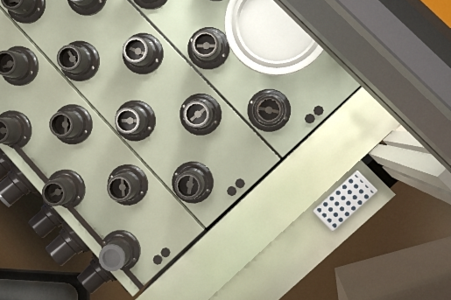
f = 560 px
Is the breadth of the white rectangular block near (337, 215) smaller than 8.4 centimeters? (Y/N) -> Y
Actual length of the white rectangular block near (337, 215), please. Give it in cm. Tell me briefly. -> About 8.2 centimeters.
Camera distance of the white rectangular block near (337, 215) (cm)? Tell me briefly. -> About 75.3 centimeters.
